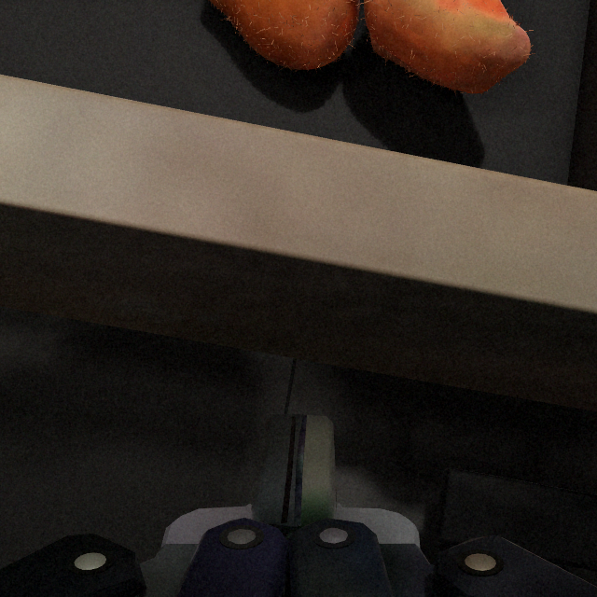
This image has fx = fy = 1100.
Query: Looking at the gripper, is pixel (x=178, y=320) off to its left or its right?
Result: left
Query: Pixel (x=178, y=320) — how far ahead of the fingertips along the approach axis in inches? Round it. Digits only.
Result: 2
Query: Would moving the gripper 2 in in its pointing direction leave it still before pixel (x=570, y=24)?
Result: yes
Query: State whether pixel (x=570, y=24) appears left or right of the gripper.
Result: right
